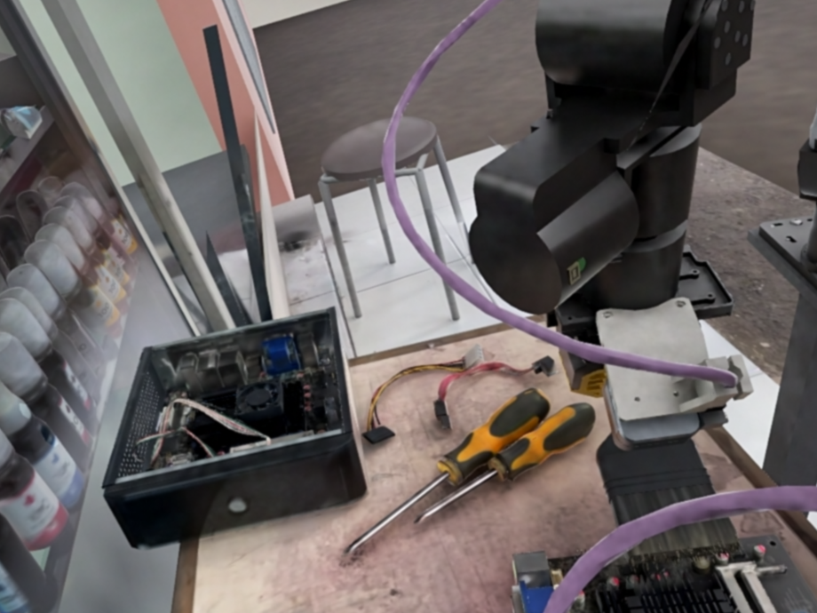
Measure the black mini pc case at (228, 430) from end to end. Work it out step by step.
Physical size ~ 19.6 cm
Edge pixels: (110, 456), (355, 403)
Size in the image = sqrt((355 - 110)**2 + (456 - 403)**2) = 251 px
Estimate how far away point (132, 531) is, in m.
0.491
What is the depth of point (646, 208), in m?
0.326
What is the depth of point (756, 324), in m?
1.629
